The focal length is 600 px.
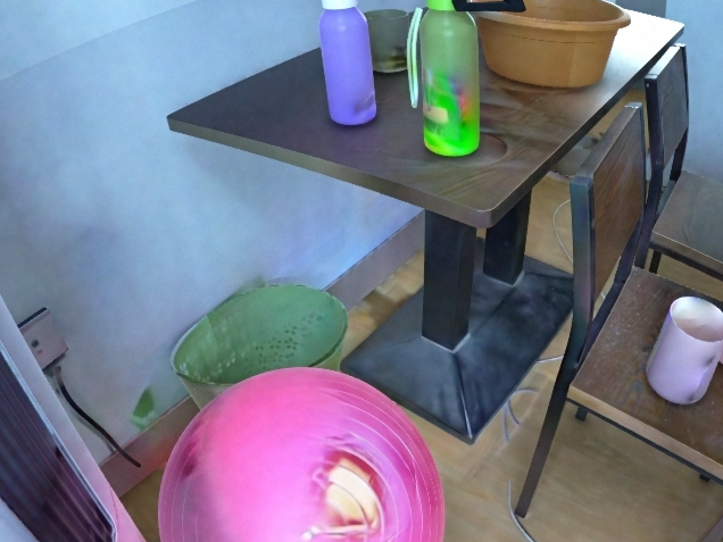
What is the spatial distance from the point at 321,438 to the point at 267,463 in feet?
0.265

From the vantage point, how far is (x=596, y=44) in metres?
0.887

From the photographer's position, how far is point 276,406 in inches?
32.72

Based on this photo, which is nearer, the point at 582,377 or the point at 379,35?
the point at 582,377

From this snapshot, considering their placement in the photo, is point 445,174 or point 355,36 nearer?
point 445,174

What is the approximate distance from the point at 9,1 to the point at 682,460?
1.196m

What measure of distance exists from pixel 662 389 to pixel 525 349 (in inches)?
25.78

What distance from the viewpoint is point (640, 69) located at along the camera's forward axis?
1039 mm

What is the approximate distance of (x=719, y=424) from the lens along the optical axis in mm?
797

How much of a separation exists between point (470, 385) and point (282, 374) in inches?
23.78

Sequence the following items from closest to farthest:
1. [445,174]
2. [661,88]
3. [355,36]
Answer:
[445,174] → [355,36] → [661,88]

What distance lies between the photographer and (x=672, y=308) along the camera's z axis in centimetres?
83.1

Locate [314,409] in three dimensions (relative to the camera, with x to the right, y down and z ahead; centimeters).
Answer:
(-6.5, 19.5, 82.7)

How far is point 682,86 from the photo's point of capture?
1.255 m

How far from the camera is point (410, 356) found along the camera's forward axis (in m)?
1.452

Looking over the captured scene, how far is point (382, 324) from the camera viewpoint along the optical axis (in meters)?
1.601

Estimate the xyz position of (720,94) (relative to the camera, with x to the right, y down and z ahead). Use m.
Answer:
(1.281, -0.634, 1.813)
